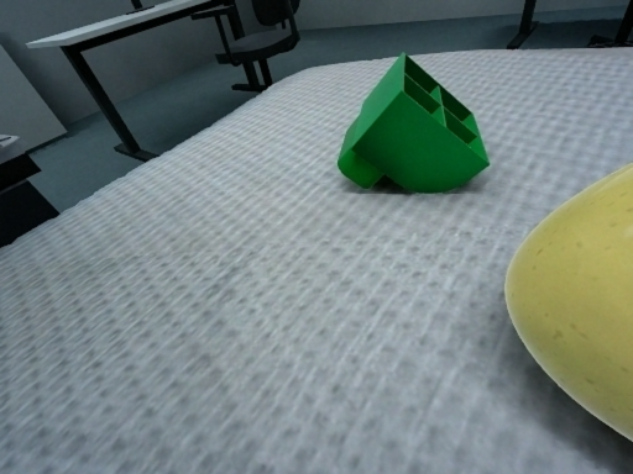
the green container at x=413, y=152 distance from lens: 0.155 metres.
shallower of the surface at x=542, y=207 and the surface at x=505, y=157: The surface at x=542, y=207.
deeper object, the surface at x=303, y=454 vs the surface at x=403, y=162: The surface at x=403, y=162.
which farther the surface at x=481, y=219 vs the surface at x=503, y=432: The surface at x=481, y=219.
